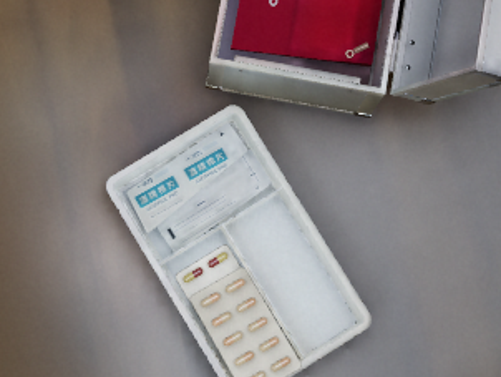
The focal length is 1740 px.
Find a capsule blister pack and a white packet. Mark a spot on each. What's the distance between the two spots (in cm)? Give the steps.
Capsule blister pack: at (209, 264), depth ≈ 160.2 cm
White packet: at (249, 170), depth ≈ 162.7 cm
Gap in the image plane ≈ 9.2 cm
Depth gap = 162.7 − 160.2 = 2.5 cm
Total distance = √(gap in the image plane² + depth gap²) = √(9.2² + 2.5²) = 9.5 cm
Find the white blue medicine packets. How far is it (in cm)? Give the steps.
Location: (191, 163)
Edges: (137, 212), (235, 131)
Size in pixels = √((235 − 137)² + (212 − 131)²) = 127 px
True size ≈ 11.8 cm
Distance = focal length × true size ÷ size in pixels = 1740 × 11.8 ÷ 127 = 161.7 cm
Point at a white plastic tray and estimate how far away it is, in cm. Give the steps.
Location: (306, 263)
Edges: (169, 141), (307, 366)
Size in pixels = √((307 − 169)² + (366 − 141)²) = 264 px
True size ≈ 23.9 cm
Distance = focal length × true size ÷ size in pixels = 1740 × 23.9 ÷ 264 = 157.5 cm
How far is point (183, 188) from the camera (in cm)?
161.6
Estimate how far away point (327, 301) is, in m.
1.608
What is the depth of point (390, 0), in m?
1.614
